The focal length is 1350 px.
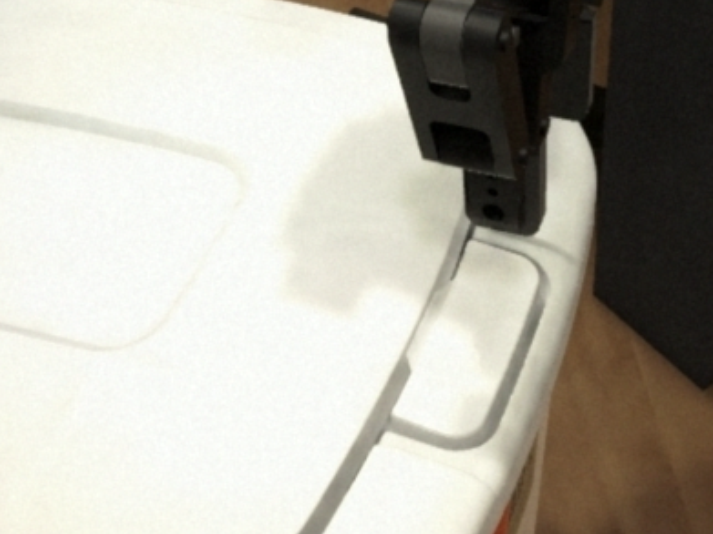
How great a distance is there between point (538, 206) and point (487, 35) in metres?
0.10

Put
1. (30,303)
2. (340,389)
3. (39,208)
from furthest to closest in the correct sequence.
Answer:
(39,208) > (30,303) > (340,389)

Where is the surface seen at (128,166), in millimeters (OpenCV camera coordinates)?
(-87, -38, 527)

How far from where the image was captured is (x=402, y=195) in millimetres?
502

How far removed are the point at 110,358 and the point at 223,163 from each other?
0.10 meters

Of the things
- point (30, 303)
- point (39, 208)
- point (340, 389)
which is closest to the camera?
point (340, 389)

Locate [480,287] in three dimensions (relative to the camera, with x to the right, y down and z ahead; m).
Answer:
(0.044, 0.007, 0.476)

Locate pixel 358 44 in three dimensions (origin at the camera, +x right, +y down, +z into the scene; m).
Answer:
(0.001, -0.092, 0.564)

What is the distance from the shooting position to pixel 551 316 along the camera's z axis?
47.6cm

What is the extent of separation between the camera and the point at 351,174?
51.1 centimetres

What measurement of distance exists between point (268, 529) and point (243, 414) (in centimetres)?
4.3

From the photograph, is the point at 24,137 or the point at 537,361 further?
the point at 24,137

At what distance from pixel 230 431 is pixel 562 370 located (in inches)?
29.83

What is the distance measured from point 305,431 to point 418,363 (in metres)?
0.05

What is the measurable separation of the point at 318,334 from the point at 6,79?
0.19 metres

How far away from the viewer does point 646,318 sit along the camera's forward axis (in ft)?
3.78

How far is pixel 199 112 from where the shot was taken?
539 mm

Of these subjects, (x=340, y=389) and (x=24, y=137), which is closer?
(x=340, y=389)

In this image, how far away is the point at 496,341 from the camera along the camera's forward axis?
461mm

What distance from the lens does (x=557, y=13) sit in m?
0.32

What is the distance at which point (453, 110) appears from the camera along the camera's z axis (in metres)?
0.31

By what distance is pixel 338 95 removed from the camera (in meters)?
0.54
